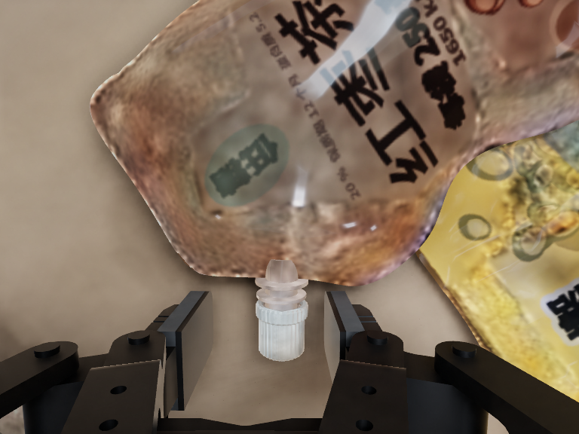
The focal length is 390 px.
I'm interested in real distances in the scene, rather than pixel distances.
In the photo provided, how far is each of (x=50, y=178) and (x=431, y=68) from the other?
0.141 m

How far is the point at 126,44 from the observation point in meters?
0.142

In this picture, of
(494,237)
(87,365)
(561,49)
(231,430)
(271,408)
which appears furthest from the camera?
(271,408)

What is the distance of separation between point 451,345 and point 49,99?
0.158m

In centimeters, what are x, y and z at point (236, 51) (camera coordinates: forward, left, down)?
(11.4, 1.6, -4.9)

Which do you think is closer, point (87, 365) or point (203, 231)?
point (87, 365)

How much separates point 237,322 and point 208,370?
0.077 feet

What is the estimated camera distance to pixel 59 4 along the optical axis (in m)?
0.141

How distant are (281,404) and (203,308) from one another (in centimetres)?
6.3

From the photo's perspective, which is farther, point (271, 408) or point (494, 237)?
point (271, 408)

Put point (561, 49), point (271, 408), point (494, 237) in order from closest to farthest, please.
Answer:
point (561, 49) → point (494, 237) → point (271, 408)

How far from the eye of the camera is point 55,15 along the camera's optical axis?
0.142 metres

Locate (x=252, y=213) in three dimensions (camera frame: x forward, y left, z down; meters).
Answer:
(0.120, 0.011, -0.001)

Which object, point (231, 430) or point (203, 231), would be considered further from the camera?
point (203, 231)

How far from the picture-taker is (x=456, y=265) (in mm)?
143

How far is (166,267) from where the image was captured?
0.152 meters

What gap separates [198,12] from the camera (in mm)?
122

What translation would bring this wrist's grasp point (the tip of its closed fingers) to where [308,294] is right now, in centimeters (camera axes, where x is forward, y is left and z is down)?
(1.9, -1.5, -0.6)

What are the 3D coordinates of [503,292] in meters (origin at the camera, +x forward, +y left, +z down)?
(0.137, -0.076, 0.027)

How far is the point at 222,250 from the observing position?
0.128 m

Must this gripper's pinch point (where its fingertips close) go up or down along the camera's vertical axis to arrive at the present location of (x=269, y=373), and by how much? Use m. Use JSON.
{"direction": "down", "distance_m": 0.027}

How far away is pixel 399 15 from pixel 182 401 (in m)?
0.121

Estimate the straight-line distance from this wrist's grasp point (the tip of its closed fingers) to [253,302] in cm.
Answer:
2.2

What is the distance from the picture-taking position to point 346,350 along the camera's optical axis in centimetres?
9.9

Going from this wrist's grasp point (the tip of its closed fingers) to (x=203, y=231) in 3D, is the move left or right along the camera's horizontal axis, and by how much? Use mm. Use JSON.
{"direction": "left", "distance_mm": 21}

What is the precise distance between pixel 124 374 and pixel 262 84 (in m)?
0.083

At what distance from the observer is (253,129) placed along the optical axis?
114 mm
